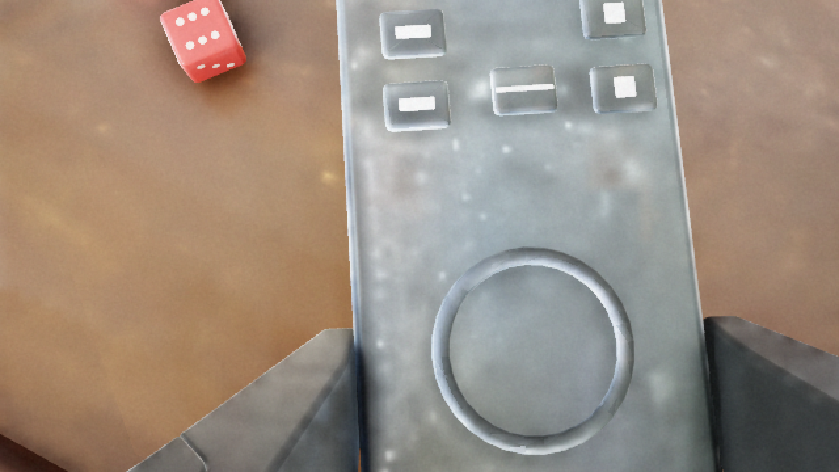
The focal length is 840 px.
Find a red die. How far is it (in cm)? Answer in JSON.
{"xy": [207, 36], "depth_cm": 19.0}
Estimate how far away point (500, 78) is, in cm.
10.2
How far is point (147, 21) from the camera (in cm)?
20.5
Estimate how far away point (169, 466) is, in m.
0.067
